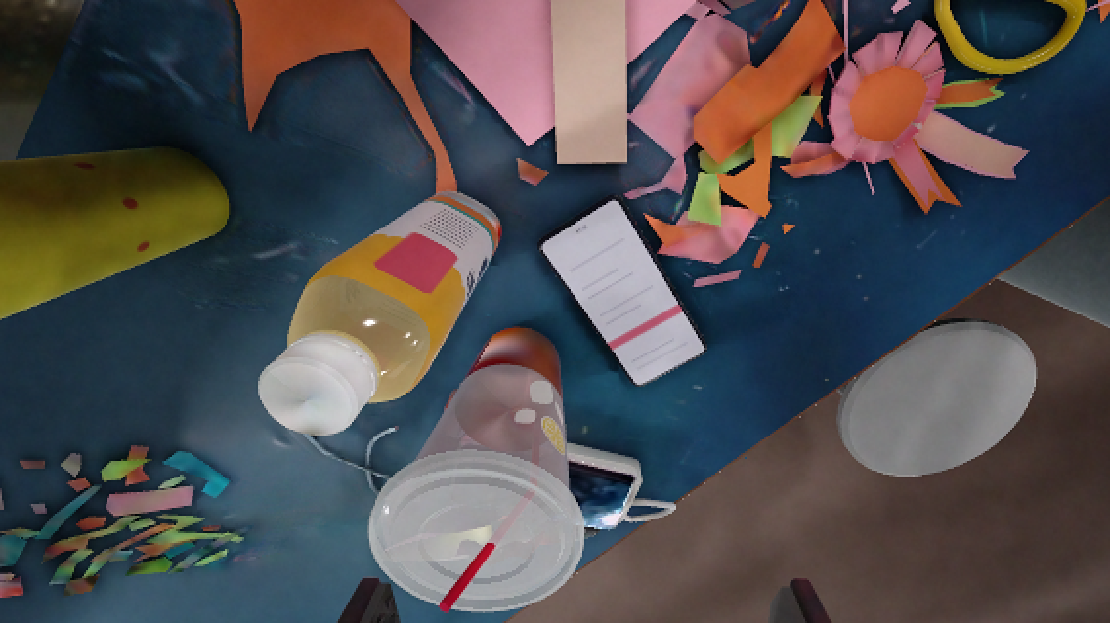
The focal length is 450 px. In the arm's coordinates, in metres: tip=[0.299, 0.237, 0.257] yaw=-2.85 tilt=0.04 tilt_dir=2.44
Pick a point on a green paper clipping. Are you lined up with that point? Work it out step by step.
Green paper clipping: pixel (704, 200)
Where the gripper would land: (583, 252)
Error right in the image ≈ 0.090 m
Error up in the image ≈ 0.038 m
Image right, in the arm's axes = (cos(yaw), sin(yaw)) = (cos(-2.85), sin(-2.85)) = (-0.958, -0.287)
Image up, in the arm's axes = (-sin(yaw), cos(yaw)) = (0.287, -0.958)
Move = error right × image right + error up × image up = 0.090 × (-0.958, -0.287) + 0.038 × (0.287, -0.958) = (-0.075, -0.062) m
New position = tip + move = (0.299, 0.237) + (-0.075, -0.062) = (0.224, 0.175) m
Length of the move = √((-0.075)² + (-0.062)²) = 0.097 m
Lined up (within 0.02 m)? 0.097 ≥ 0.02, so no
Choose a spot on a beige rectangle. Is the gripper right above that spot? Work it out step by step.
Beige rectangle: pixel (579, 6)
Where the gripper would land: (583, 252)
Error right in the image ≈ -0.001 m
Error up in the image ≈ 0.157 m
Image right, in the arm's axes = (cos(yaw), sin(yaw)) = (cos(-2.85), sin(-2.85)) = (-0.958, -0.287)
Image up, in the arm's axes = (-sin(yaw), cos(yaw)) = (0.287, -0.958)
Move = error right × image right + error up × image up = -0.001 × (-0.958, -0.287) + 0.157 × (0.287, -0.958) = (0.046, -0.150) m
New position = tip + move = (0.299, 0.237) + (0.046, -0.150) = (0.345, 0.087) m
Length of the move = √(0.046² + (-0.150)²) = 0.157 m
Lined up (within 0.02 m)? 0.157 ≥ 0.02, so no
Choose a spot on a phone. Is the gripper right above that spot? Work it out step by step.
Phone: pixel (659, 344)
Where the gripper would land: (583, 252)
Error right in the image ≈ 0.062 m
Error up in the image ≈ -0.081 m
Image right, in the arm's axes = (cos(yaw), sin(yaw)) = (cos(-2.85), sin(-2.85)) = (-0.958, -0.287)
Image up, in the arm's axes = (-sin(yaw), cos(yaw)) = (0.287, -0.958)
Move = error right × image right + error up × image up = 0.062 × (-0.958, -0.287) + (-0.081) × (0.287, -0.958) = (-0.083, 0.060) m
New position = tip + move = (0.299, 0.237) + (-0.083, 0.060) = (0.216, 0.297) m
Length of the move = √((-0.083)² + 0.060²) = 0.102 m
Lined up (within 0.02 m)? 0.102 ≥ 0.02, so no
